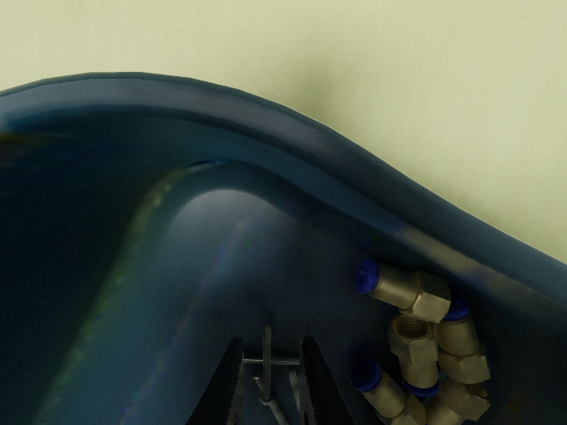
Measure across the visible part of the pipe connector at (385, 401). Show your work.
True size ≈ 1.5 cm
Edges: (375, 412), (401, 386)
Size in pixels = √((401 - 375)² + (412 - 386)²) = 37 px
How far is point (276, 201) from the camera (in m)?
0.10
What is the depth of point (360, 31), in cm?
8.9
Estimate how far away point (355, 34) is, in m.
0.09
